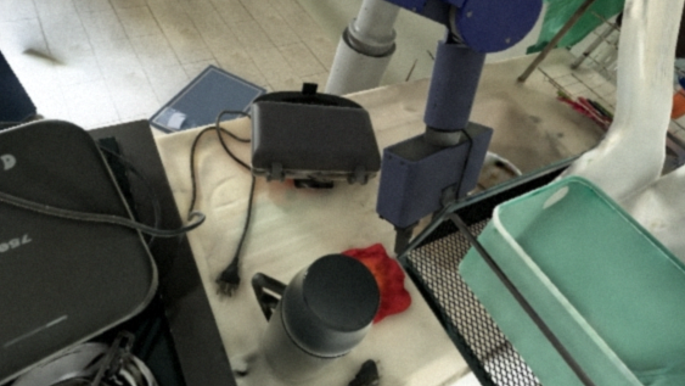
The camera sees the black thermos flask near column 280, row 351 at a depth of 14 in.
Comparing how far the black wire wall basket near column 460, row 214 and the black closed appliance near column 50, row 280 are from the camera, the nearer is the black wire wall basket.
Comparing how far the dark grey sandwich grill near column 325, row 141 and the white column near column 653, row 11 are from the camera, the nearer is the white column.
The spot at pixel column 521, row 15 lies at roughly 10 in from the camera.
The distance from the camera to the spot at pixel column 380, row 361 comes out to 18 in.
